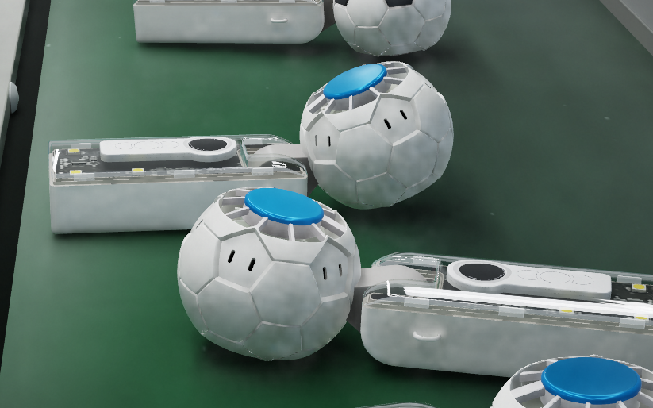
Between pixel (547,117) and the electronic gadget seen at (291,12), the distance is 16.8cm.
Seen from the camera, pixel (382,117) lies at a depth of 79.8cm.
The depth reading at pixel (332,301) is 67.1cm.
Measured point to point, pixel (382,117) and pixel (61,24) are 38.1cm apart.
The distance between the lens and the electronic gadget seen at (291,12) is 106.3cm.
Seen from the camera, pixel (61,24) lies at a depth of 112.9cm.
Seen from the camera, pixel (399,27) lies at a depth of 104.5cm.
